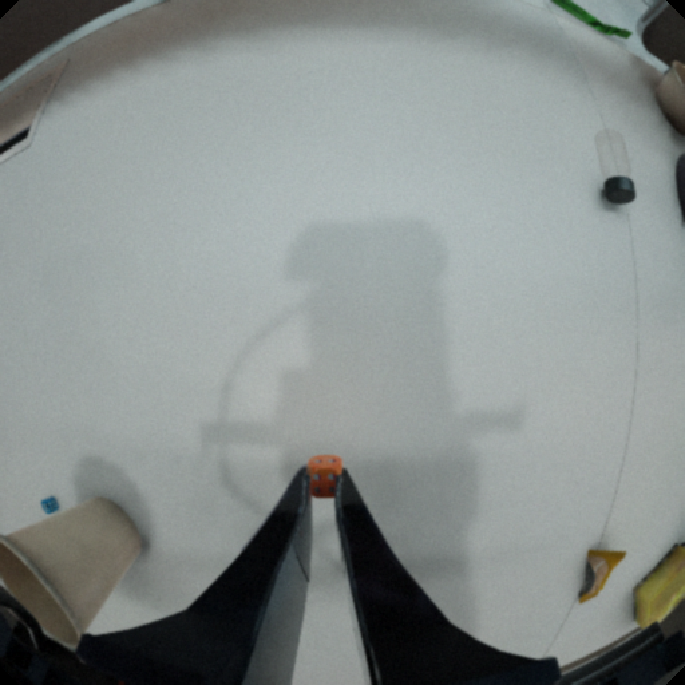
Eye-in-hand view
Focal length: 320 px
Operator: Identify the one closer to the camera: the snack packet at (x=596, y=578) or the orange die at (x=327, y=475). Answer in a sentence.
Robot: The orange die is in front.
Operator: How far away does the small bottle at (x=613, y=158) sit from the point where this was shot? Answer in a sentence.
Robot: Its depth is about 13.8 cm.
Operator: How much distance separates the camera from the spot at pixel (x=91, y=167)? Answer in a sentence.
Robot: That's 16.2 cm.
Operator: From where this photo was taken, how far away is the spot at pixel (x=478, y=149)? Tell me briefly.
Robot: 16.0 cm from the camera.
